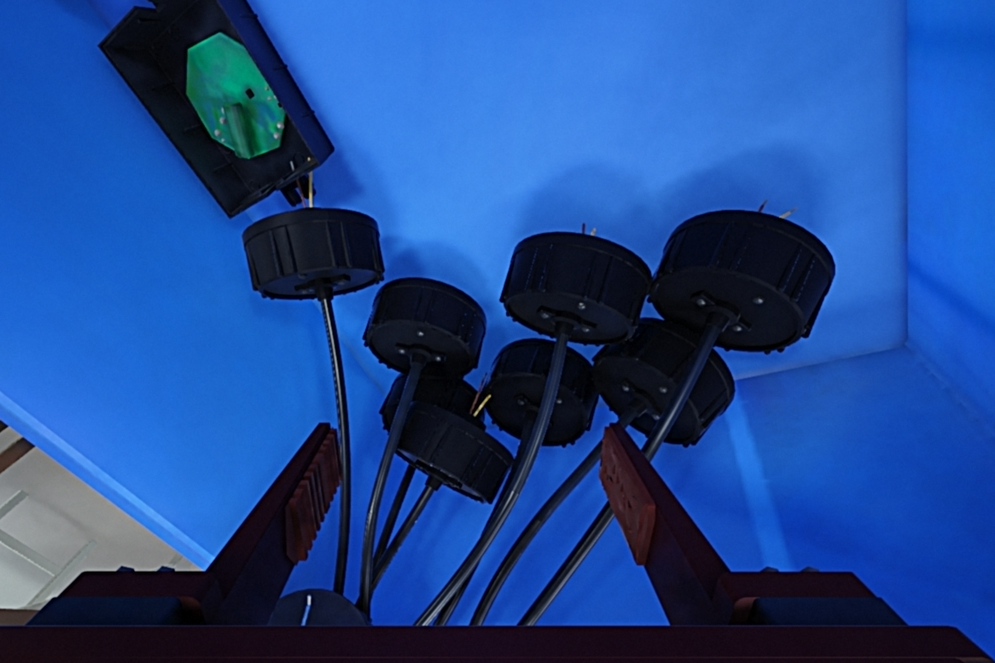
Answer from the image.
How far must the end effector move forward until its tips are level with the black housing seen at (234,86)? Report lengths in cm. 13.1 cm
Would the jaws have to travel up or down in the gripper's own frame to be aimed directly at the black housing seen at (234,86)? up
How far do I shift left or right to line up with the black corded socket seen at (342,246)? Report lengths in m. 0.063 m left
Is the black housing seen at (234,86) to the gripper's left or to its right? left
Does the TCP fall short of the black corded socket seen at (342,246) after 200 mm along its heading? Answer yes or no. no
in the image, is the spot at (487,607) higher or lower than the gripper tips lower
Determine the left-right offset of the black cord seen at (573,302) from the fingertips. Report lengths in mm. 48 mm right
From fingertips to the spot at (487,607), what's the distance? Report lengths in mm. 97 mm
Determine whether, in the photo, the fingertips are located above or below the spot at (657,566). above
